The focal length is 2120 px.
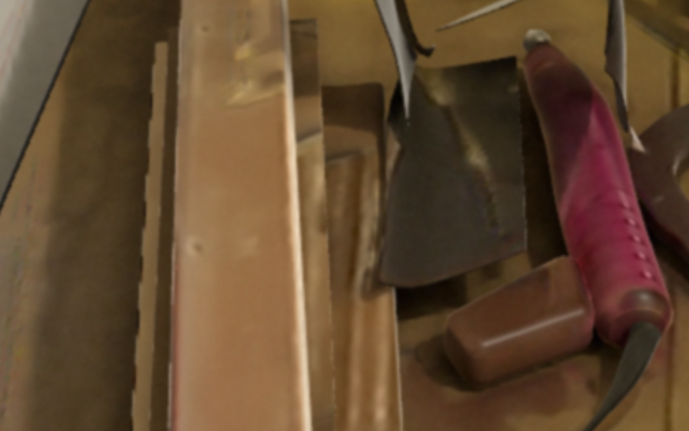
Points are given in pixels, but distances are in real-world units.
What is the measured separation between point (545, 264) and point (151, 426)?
0.530 feet

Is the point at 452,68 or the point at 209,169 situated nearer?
the point at 209,169

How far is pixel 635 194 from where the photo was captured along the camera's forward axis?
2.353 feet

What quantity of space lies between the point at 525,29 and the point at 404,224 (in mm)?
178

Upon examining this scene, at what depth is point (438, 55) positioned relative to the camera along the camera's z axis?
829mm

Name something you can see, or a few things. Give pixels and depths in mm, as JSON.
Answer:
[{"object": "long wooden strip", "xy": [224, 290], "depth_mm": 592}, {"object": "dark flat sheet", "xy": [444, 231], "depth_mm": 694}]

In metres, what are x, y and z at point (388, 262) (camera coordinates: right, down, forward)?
(0.014, 0.015, 0.672)

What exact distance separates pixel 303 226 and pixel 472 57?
18.9 centimetres

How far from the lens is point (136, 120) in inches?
31.23

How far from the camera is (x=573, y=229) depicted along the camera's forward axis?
69.9cm

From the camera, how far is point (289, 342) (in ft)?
1.86

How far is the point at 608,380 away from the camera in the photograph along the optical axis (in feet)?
2.19

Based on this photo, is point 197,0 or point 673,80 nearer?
point 197,0

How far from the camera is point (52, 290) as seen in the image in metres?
0.71

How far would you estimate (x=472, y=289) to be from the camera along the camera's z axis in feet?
2.32

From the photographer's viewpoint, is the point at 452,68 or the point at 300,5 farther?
the point at 300,5

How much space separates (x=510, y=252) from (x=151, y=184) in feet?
0.41

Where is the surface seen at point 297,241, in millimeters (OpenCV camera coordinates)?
(-14, 8, 625)
